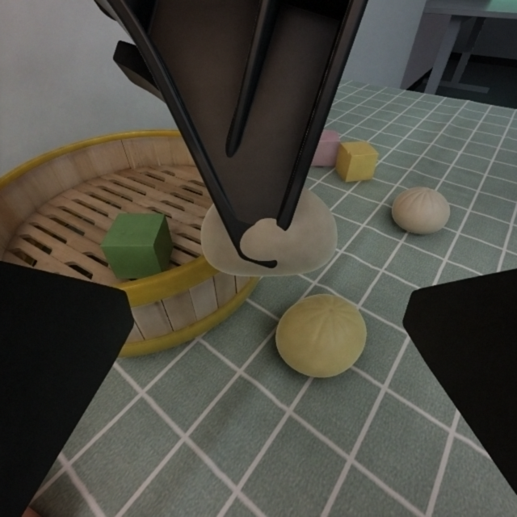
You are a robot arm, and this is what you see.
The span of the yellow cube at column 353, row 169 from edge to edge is five centimetres.
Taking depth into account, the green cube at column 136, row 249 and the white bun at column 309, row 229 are fourteen centimetres apart.
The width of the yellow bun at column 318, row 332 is five centimetres.
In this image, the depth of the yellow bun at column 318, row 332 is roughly seventeen centimetres.
